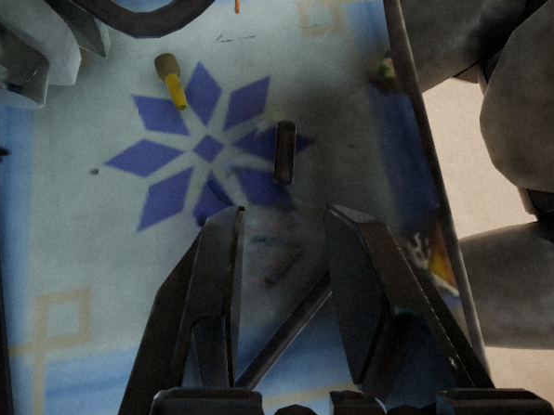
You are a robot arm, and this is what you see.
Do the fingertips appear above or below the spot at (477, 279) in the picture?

above

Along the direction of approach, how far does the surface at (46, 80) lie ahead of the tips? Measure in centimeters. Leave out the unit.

3.8

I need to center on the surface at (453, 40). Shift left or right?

right

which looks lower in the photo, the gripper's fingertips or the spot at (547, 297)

the spot at (547, 297)

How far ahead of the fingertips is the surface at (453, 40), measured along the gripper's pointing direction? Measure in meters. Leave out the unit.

0.206

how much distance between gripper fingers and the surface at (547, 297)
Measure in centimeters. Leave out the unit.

22.9

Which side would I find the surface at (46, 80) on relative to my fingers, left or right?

left

